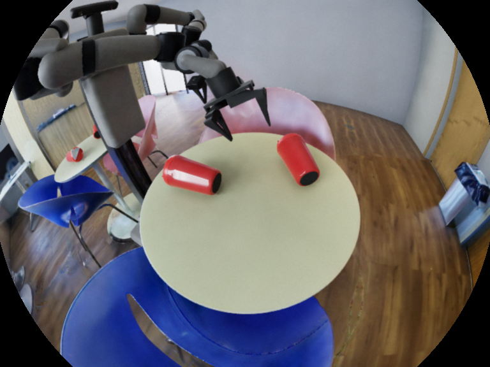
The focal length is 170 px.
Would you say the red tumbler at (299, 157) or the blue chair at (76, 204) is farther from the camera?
blue chair
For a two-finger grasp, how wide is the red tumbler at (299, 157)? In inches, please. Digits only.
2.9
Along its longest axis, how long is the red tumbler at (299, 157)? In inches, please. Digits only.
5.5
